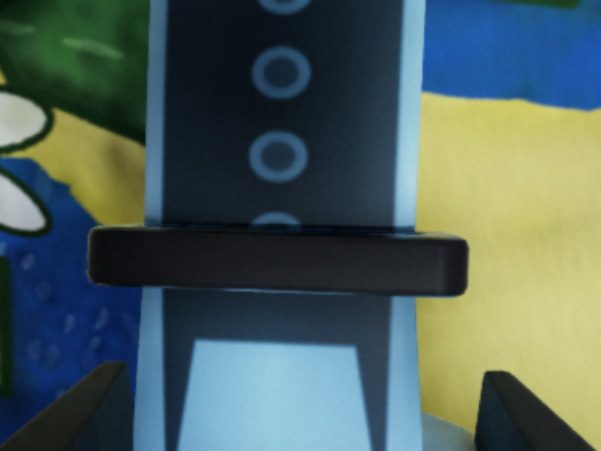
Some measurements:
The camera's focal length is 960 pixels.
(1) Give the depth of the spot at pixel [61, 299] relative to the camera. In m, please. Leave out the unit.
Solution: 0.155
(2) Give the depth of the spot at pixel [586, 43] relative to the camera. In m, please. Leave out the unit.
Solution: 0.135
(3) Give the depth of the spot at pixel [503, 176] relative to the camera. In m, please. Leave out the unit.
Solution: 0.146
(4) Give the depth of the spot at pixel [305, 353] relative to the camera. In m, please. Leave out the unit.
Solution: 0.073
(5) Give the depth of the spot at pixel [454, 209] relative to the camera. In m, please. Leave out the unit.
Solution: 0.150
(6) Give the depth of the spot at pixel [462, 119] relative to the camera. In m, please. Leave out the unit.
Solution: 0.142
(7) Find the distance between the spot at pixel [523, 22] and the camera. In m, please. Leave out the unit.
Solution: 0.134
